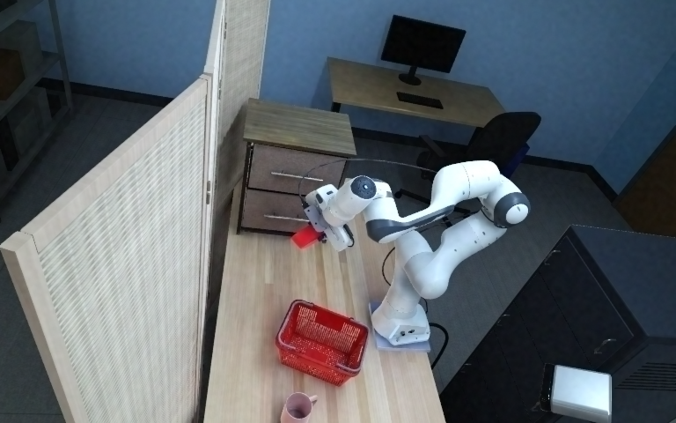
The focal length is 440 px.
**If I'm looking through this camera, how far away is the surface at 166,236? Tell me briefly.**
I'd estimate 0.70 meters.

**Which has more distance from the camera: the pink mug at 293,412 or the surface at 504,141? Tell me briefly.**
Farther: the surface at 504,141

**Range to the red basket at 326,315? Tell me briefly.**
1.49 meters or so.

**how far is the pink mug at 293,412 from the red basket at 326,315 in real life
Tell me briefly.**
Best guess: 0.32 meters.

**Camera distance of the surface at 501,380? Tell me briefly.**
1.54 meters.

